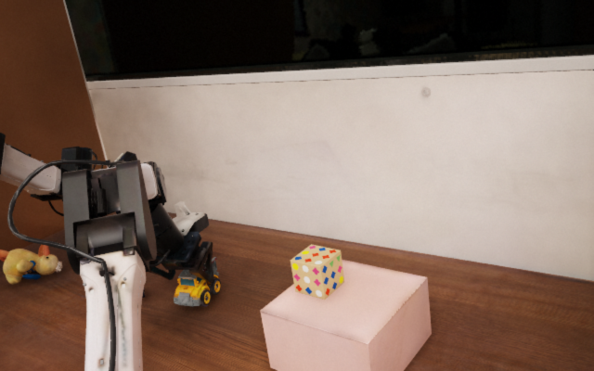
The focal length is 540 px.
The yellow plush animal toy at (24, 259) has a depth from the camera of one thousand one hundred ninety-nine millimetres.
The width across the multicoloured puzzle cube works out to seventy-eight millimetres.
